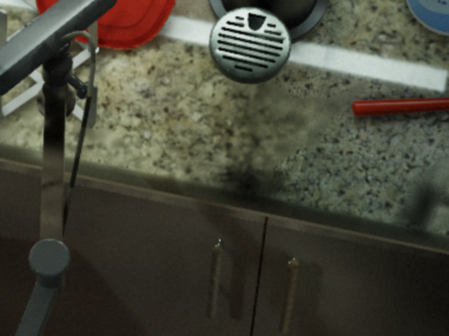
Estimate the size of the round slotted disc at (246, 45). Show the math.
Real size ≈ 9.0 cm
Endpoints: (208, 45), (290, 45)
Apparent size = 290 - 208 = 82 px
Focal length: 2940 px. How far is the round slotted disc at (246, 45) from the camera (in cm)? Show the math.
Distance = focal length * real size / apparent size = 2940 * 9.0 / 82 = 322.7 cm
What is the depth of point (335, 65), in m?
3.280
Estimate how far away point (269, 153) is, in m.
3.233
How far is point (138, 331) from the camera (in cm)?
373.3
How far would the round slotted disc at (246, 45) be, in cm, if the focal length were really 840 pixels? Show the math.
Distance = focal length * real size / apparent size = 840 * 9.0 / 82 = 92.2 cm
